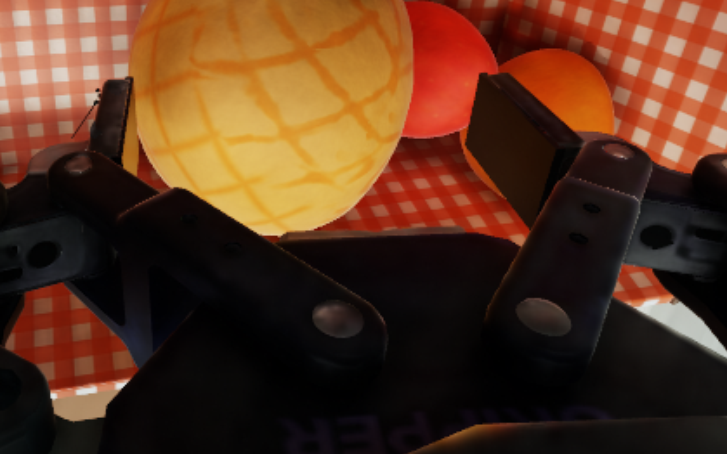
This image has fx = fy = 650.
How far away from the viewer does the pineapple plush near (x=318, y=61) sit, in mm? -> 152 millimeters.
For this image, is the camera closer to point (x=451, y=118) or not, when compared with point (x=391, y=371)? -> No.
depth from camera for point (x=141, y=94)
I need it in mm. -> 165 millimeters.
